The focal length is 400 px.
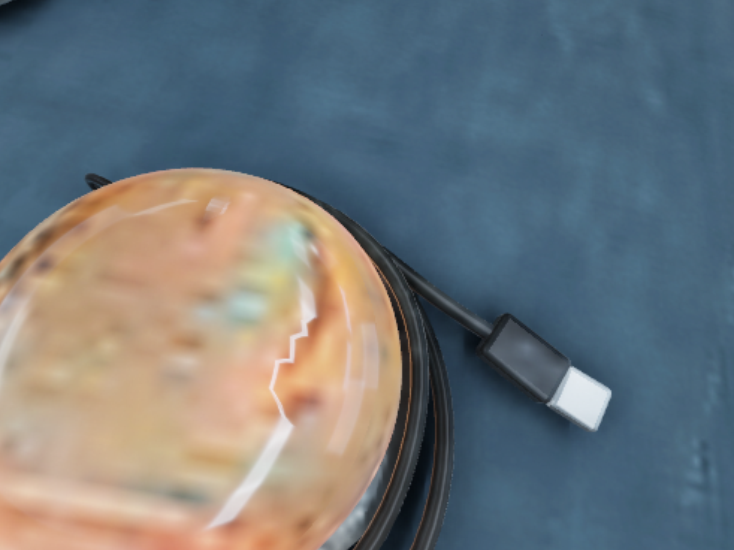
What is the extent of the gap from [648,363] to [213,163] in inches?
5.29

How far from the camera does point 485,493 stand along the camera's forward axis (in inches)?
3.83

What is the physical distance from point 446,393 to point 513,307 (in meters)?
0.03

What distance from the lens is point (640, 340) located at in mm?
110

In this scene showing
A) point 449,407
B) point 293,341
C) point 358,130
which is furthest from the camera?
point 358,130

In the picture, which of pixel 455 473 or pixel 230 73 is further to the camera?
pixel 230 73

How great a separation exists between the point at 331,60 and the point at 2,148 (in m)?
0.10

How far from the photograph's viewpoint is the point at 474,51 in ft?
0.44

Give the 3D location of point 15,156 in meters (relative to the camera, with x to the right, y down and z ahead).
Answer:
(-0.097, -0.033, 0.110)

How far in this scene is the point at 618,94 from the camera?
5.24 inches

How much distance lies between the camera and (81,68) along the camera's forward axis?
0.390ft

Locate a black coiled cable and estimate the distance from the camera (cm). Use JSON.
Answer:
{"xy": [550, 383], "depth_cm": 9.4}

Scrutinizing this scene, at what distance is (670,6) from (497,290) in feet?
0.46

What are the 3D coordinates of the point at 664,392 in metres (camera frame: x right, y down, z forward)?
(0.080, 0.031, 0.107)

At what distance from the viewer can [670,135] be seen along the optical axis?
0.13 meters

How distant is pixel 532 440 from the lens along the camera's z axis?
3.99 inches

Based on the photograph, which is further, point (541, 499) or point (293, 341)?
point (541, 499)

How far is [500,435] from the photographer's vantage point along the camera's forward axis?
0.10m
